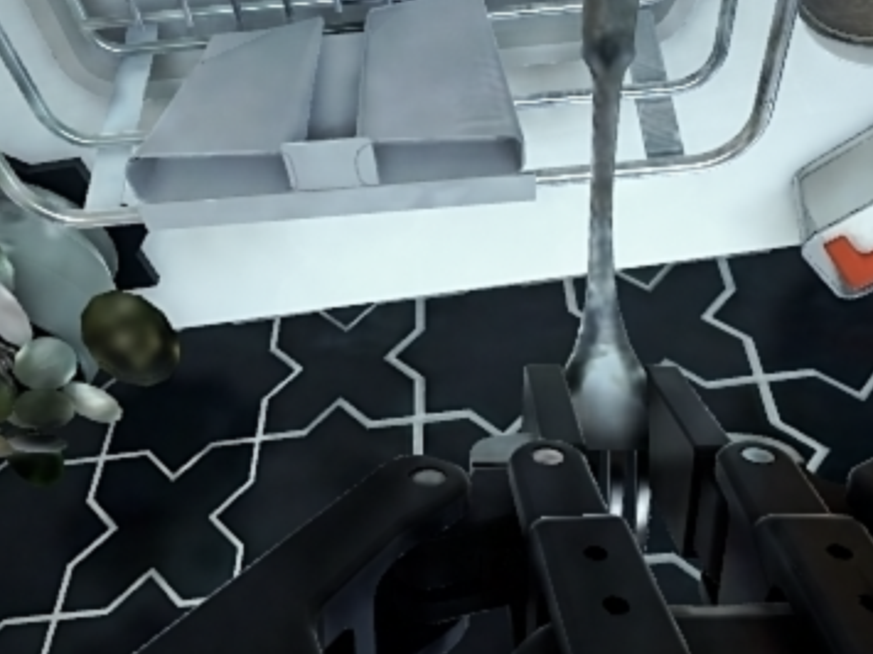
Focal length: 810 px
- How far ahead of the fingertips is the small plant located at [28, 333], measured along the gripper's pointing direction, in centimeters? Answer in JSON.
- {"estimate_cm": 24.1}
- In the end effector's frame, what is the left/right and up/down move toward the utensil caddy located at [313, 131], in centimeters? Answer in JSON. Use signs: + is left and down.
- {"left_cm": 8.9, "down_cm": -3.2}
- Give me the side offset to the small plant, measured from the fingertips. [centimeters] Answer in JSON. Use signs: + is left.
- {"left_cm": 24.4}
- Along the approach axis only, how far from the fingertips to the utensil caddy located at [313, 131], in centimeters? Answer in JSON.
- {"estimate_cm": 21.1}
